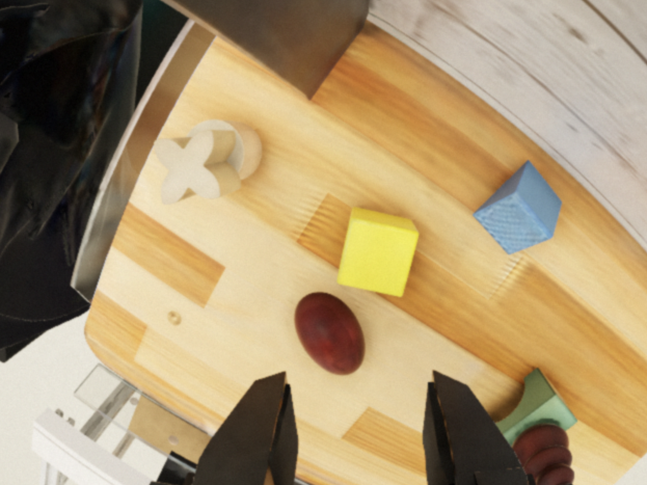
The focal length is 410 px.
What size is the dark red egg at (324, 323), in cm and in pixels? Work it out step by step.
True size ≈ 4.8 cm
Edge pixels: (307, 295), (353, 372)
Size in pixels = √((353 - 307)² + (372 - 295)²) = 90 px
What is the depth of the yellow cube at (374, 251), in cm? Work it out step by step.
True size ≈ 2.9 cm
Edge pixels: (344, 245), (412, 259)
Size in pixels = √((412 - 344)² + (259 - 245)²) = 69 px
Depth = focal length × true size / size in pixels = 410 × 2.9 / 69 = 17.2 cm
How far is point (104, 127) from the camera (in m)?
0.282
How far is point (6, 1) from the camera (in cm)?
14.0
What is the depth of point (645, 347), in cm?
22.0
